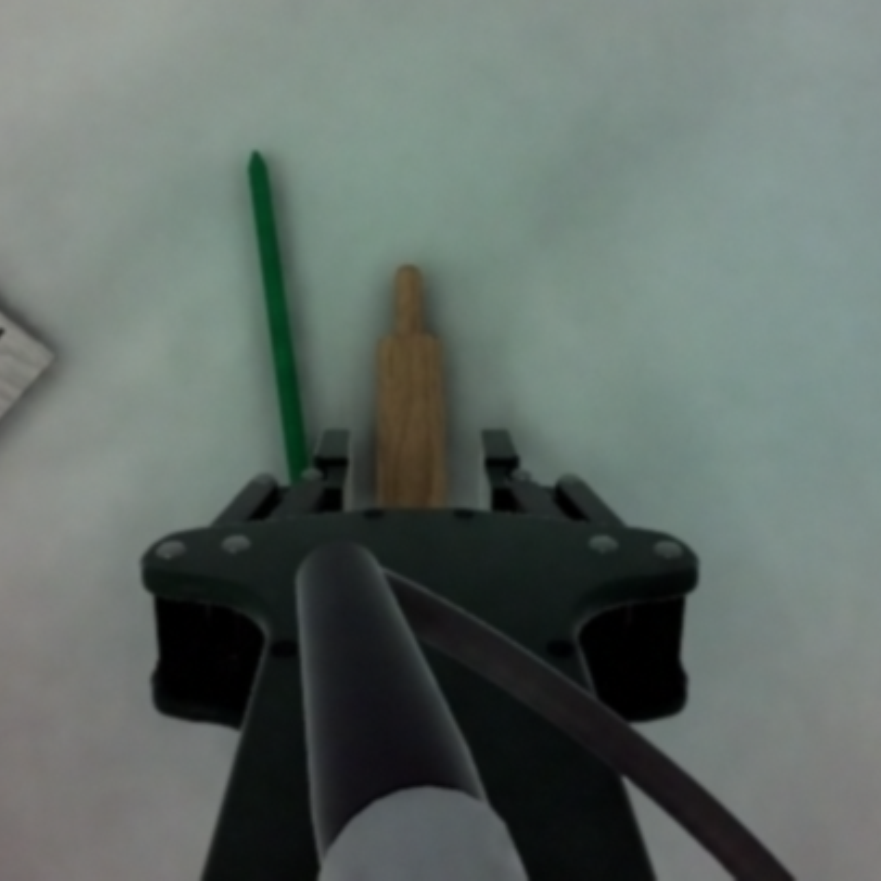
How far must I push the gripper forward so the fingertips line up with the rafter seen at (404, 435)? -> approximately 0.015 metres
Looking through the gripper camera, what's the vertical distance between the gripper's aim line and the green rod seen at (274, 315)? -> up by 0.029 metres
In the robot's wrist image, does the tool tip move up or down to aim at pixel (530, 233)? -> up
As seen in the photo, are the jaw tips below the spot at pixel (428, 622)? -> no
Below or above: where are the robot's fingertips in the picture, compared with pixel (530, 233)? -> below
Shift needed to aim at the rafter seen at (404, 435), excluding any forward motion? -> left by 0.003 metres, up by 0.003 metres
